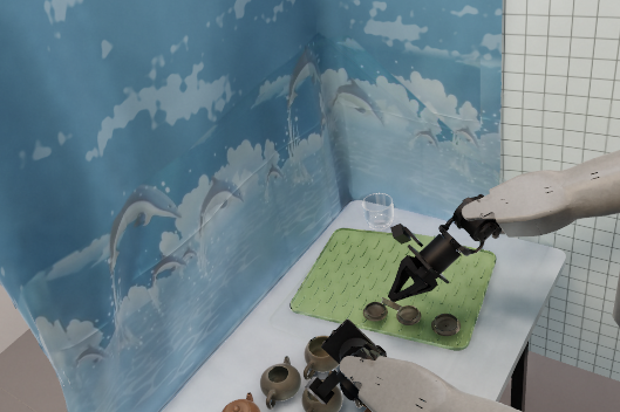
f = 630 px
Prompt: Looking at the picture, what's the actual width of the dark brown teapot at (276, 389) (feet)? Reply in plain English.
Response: The real-world width of the dark brown teapot at (276, 389) is close to 0.3 ft.

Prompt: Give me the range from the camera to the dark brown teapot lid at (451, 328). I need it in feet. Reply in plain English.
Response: The range from the camera to the dark brown teapot lid at (451, 328) is 4.2 ft.

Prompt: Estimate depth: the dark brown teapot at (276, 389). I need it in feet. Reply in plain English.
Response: From the viewpoint of this photo, the dark brown teapot at (276, 389) is 4.0 ft away.

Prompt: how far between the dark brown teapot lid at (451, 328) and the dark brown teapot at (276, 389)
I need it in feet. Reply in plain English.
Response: Taking depth into account, the dark brown teapot lid at (451, 328) and the dark brown teapot at (276, 389) are 1.2 ft apart.

